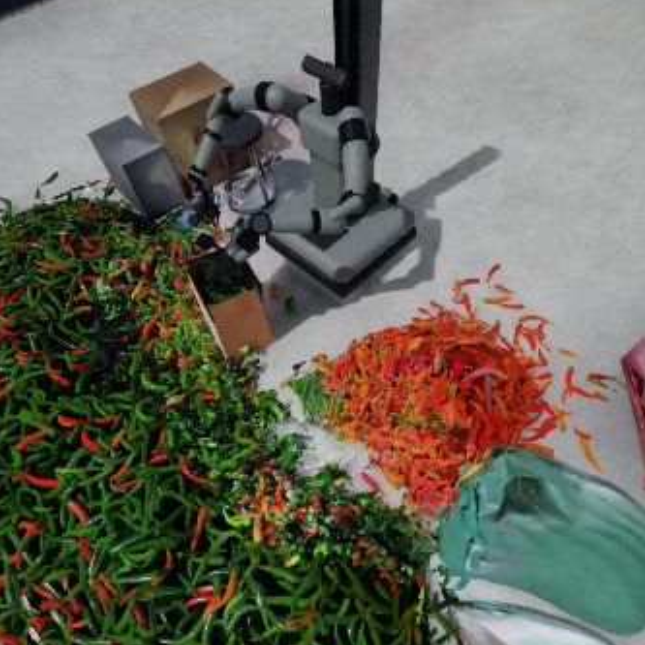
[request] how far is the round stool seen at (243, 132) from the crumpled green slab seen at (541, 522) in real life
[reply] about 1.85 metres
[request] Camera-to-round stool seen at (243, 132) range?
[reply] about 1.95 metres
[request] At what distance from the camera does pixel (529, 587) appear?
[reply] about 1.12 metres
[request] the depth at the grey case seen at (155, 186)?
[reply] about 2.11 metres
[request] quick check: the crumpled green slab seen at (541, 522) or pixel (181, 316) closer to cam?
[reply] the crumpled green slab seen at (541, 522)
[request] Which lies at a shorter distance from the camera: pixel (190, 74) or pixel (99, 419)?
[reply] pixel (99, 419)
